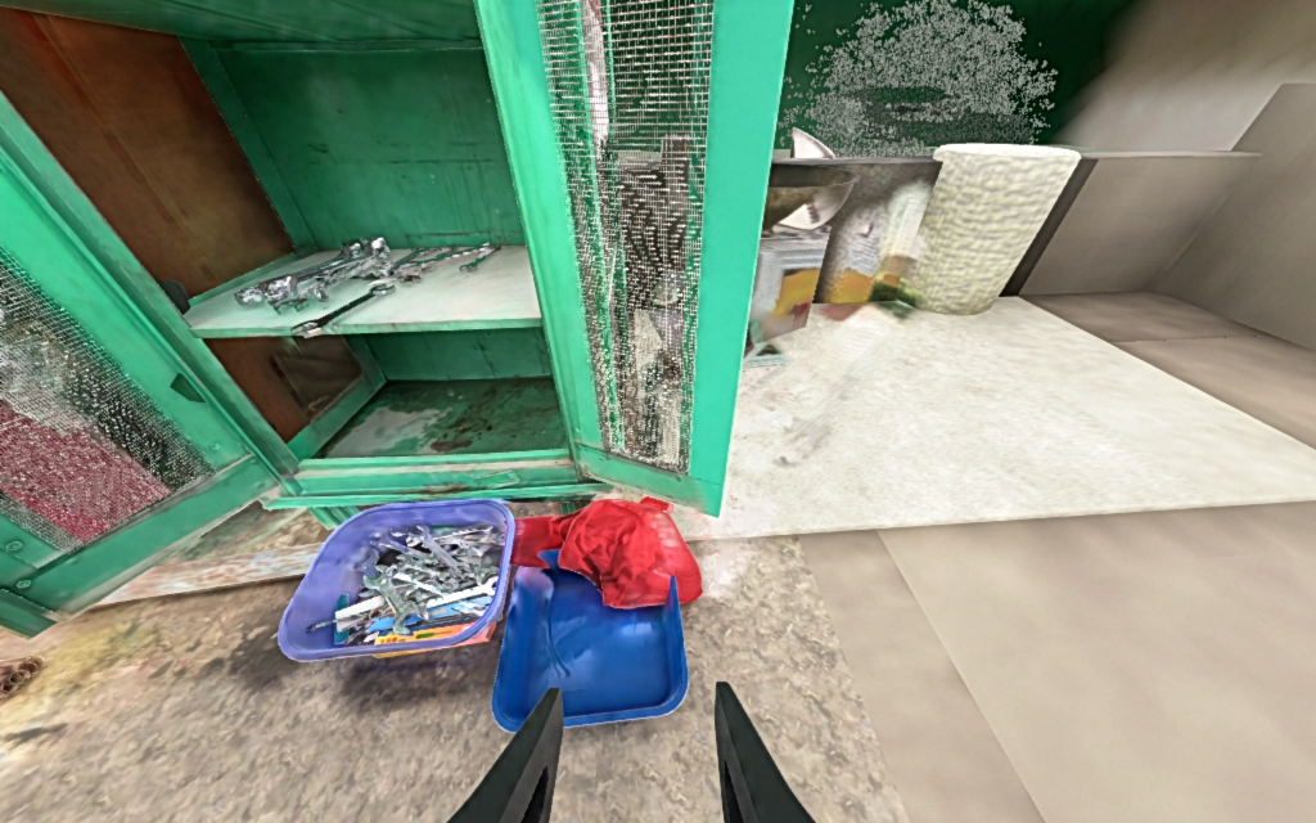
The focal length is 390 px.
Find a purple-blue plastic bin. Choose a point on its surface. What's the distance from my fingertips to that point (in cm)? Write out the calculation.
Where the fingertips would meet: pixel (638, 700), depth ≈ 10.3 cm
Purple-blue plastic bin: pixel (315, 589), depth ≈ 59.3 cm
Forward = object depth − fingertip depth = 59.3 − 10.3 = 49.0 cm
Right of the fingertips ≈ -51.8 cm
Down from the fingertips ≈ 19.4 cm
Total distance = √(forward² + right² + down²) = √(49.0² + (-51.8)² + 19.4²) = 73.9 cm
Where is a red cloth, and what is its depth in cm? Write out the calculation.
Location: (608, 557)
Opposite edges: (509, 559), (690, 549)
Span in the image = √((690 − 509)² + (559 − 549)²) = 181 px
Actual span ≈ 29.3 cm
Distance from the camera = focal length × actual span ÷ span in the image = 390 × 29.3 ÷ 181 = 63.1 cm
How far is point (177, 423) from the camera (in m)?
0.525
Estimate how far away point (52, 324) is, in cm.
41.9
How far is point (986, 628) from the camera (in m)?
0.619
